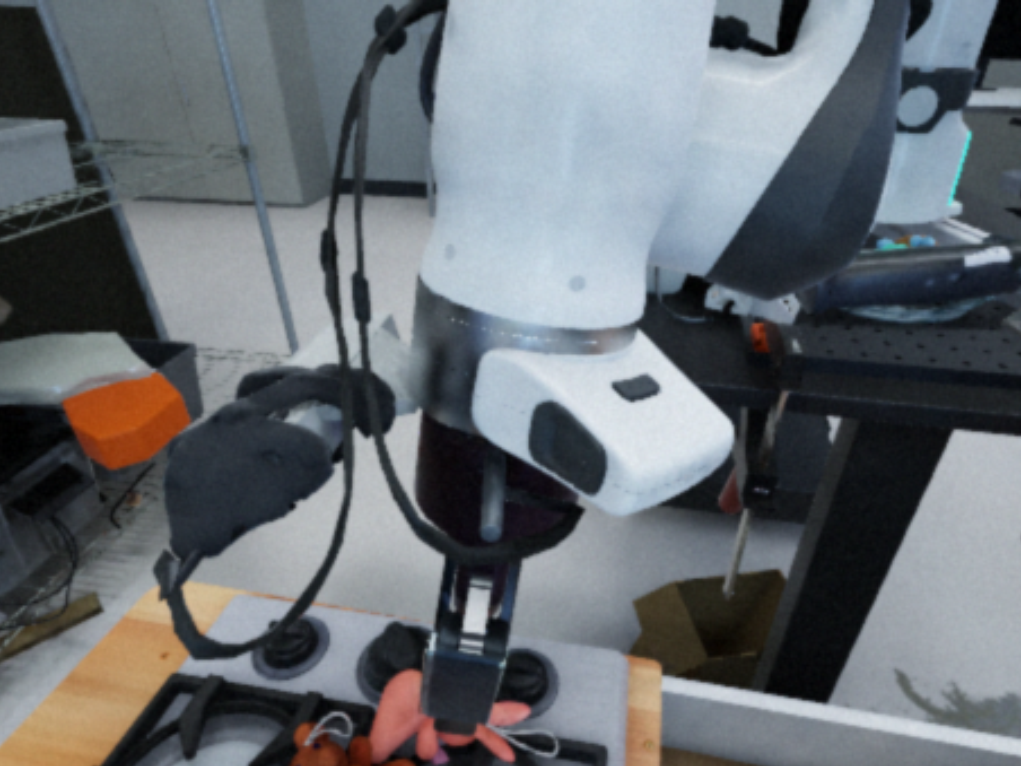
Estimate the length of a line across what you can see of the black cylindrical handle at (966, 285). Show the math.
Physical span: about 5.8 cm
Opposite edges: (961, 244), (969, 309)
Span in the image = sqrt((969 - 961)^2 + (309 - 244)^2) = 65 px
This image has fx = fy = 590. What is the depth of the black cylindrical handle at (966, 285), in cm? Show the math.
Distance from the camera = focal length * physical span / span in the image = 590 * 5.8 / 65 = 52.6 cm
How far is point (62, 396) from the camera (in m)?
1.064
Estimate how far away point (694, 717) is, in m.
0.422
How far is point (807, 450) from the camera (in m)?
1.352
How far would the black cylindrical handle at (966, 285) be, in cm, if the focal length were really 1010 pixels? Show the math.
Distance from the camera = focal length * physical span / span in the image = 1010 * 5.8 / 65 = 90.1 cm
